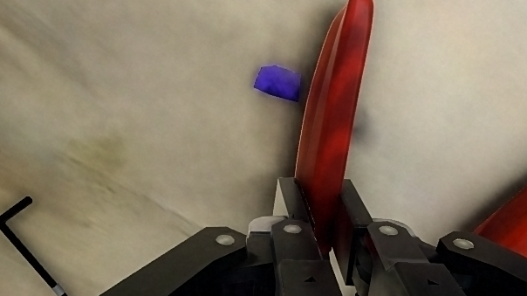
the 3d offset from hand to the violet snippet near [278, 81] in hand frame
left 1.3 cm, then up 4.4 cm, then forward 0.6 cm
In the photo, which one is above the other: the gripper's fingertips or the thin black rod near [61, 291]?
the gripper's fingertips
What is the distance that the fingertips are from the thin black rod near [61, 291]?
approximately 11.0 cm
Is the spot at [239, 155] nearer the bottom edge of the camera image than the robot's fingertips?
no
